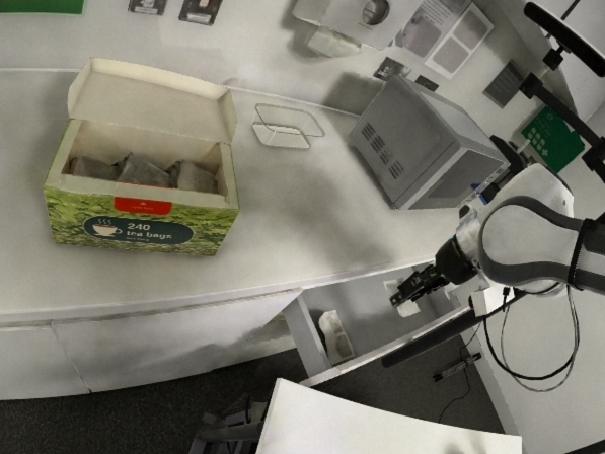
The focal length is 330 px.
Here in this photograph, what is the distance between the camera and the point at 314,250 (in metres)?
0.608

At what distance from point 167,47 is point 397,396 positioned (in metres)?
1.828

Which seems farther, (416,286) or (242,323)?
(242,323)

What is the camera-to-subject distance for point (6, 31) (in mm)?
393

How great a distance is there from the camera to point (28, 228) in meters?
0.349

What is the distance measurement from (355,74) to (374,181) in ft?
1.197

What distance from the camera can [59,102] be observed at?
497 mm

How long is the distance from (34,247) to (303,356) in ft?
1.821

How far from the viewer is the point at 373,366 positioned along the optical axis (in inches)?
63.24

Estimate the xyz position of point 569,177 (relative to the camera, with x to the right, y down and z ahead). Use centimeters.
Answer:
(161.0, -28.6, 148.7)

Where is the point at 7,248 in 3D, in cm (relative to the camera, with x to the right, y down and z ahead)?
(-40.3, 3.2, 31.5)

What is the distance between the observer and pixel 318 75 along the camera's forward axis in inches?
35.39

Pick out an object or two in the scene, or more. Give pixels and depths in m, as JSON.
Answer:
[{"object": "grey microwave", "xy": [428, 147], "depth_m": 0.723}, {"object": "clear food box", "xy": [290, 120], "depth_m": 0.815}]

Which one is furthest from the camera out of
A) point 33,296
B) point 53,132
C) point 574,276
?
point 53,132

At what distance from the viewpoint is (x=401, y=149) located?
30.87 inches

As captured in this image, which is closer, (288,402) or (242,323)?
(288,402)

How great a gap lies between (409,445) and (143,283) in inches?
25.59

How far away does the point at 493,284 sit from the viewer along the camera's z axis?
42.3 centimetres
